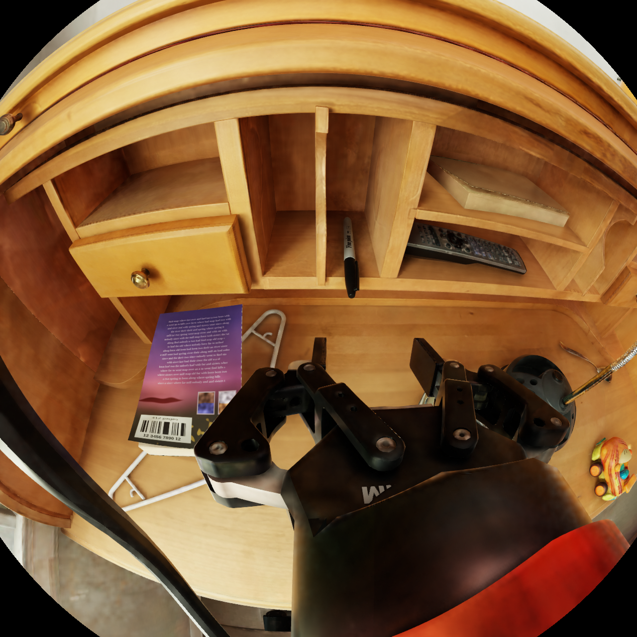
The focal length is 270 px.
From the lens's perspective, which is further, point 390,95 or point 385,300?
point 385,300

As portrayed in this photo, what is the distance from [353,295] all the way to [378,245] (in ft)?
0.24

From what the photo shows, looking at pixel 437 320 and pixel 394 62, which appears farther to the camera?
pixel 437 320

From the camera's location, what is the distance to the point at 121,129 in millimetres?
127

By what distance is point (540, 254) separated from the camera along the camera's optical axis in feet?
0.96

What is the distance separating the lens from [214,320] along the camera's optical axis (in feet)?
0.93

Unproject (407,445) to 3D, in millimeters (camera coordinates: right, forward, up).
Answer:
(28, 75, -40)

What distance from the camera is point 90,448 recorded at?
10.80 inches

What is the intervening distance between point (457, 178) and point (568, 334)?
19.71 inches

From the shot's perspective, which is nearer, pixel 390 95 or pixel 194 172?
pixel 390 95

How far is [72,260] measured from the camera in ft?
0.91

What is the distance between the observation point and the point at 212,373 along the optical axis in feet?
0.80

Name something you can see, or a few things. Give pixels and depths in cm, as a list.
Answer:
- white hanger (281, 330): 41.0 cm
- book (496, 182): 22.7 cm
- black remote (471, 250): 27.3 cm

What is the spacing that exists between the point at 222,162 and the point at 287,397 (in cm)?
17.1

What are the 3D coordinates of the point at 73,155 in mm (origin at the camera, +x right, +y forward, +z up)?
(-216, 130, 143)

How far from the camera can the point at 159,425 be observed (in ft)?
0.65

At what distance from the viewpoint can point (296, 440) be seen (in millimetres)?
315

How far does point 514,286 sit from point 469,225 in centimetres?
13.1
